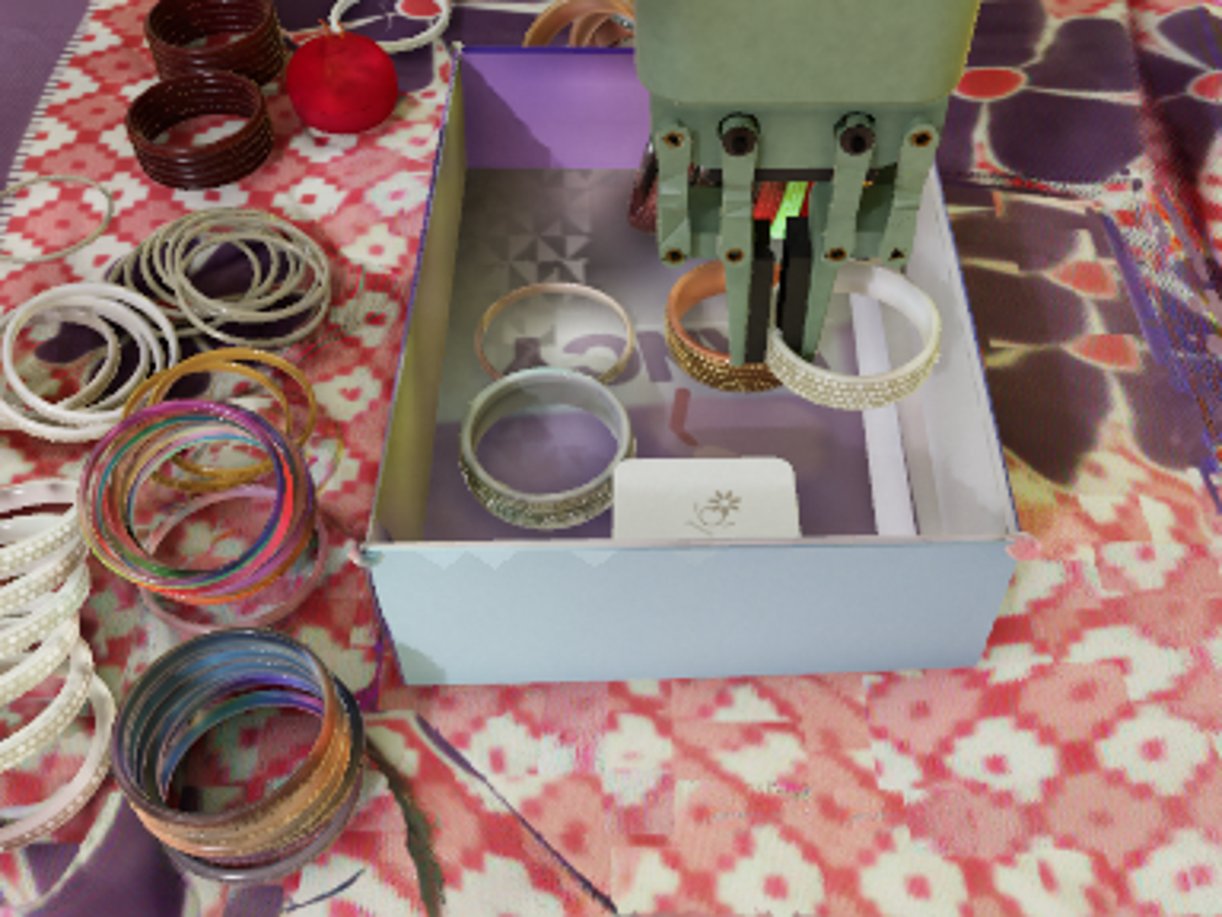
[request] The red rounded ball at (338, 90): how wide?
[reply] 52 mm
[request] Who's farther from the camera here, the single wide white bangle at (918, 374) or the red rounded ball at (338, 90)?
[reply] the red rounded ball
